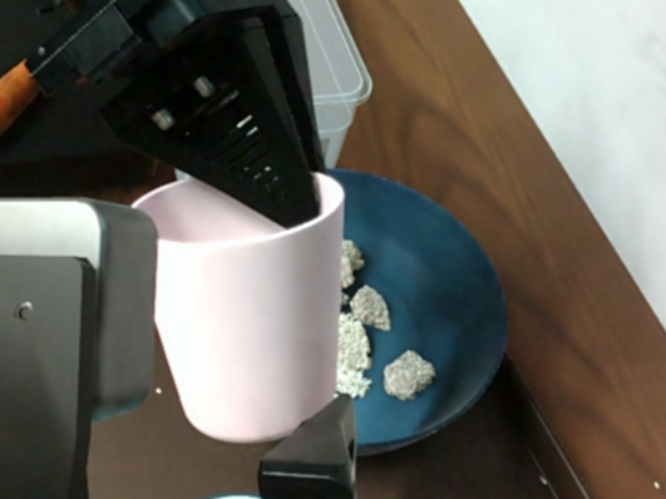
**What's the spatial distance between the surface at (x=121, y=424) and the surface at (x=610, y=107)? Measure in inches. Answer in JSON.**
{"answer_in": 16.1}

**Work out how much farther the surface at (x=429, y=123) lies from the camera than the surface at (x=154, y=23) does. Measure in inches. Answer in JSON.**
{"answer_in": 16.9}

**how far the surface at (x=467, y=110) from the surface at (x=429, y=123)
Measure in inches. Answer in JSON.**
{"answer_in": 1.6}

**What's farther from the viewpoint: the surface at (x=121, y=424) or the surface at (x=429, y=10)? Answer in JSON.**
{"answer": "surface at (x=429, y=10)"}

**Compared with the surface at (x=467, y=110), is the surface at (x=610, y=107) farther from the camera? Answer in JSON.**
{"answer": false}

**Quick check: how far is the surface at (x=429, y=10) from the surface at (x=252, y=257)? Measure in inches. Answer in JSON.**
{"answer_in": 23.6}

